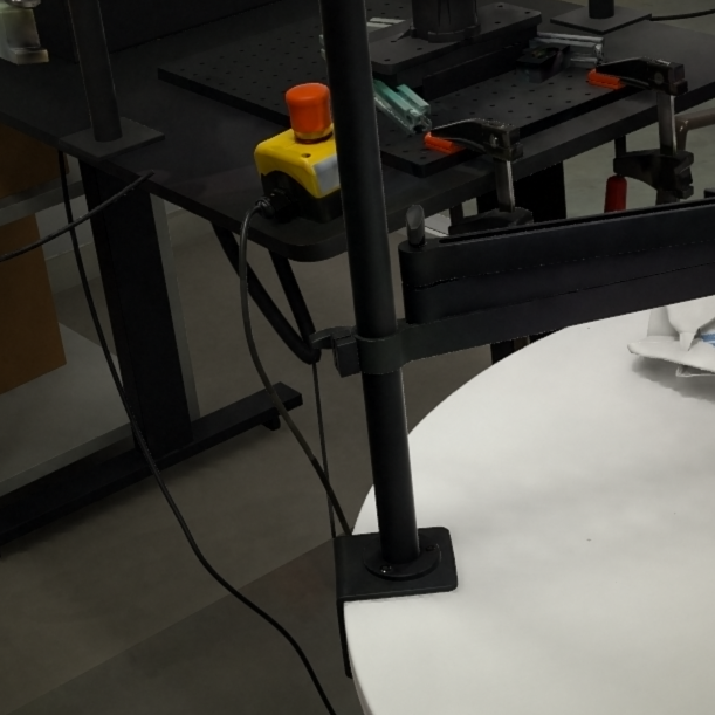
[INFO] the point at <290, 301> vs the black clamp stand at pixel <353, 55> nearer camera: black clamp stand at pixel <353, 55>
[INFO] nearest to cam (the yellow emergency stop box at pixel <308, 108>|the point at <361, 87>): point at <361, 87>
[INFO] depth to the point at <641, 620> (meters): 1.1
[INFO] the point at <300, 213> z distance from camera (meters): 1.4
[INFO] camera range to the point at <153, 70> (meters): 1.8
[INFO] depth of the point at <599, 529> (meters): 1.2
